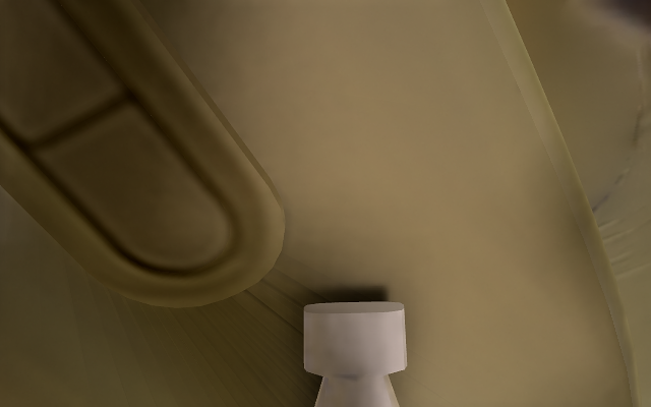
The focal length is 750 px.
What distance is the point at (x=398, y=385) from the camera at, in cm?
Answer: The point at (x=398, y=385) sits 17.8 centimeters from the camera.
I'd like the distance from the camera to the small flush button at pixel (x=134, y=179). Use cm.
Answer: The small flush button at pixel (x=134, y=179) has a depth from the camera of 13.9 centimeters.
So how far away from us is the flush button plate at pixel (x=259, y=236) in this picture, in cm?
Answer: From the viewpoint of this photo, the flush button plate at pixel (x=259, y=236) is 14.7 centimeters away.
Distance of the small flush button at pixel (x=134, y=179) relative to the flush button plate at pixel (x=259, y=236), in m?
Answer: A string stretched from the flush button plate at pixel (x=259, y=236) to the small flush button at pixel (x=134, y=179) would measure 0.026 meters.
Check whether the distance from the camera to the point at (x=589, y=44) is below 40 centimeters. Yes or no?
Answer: no
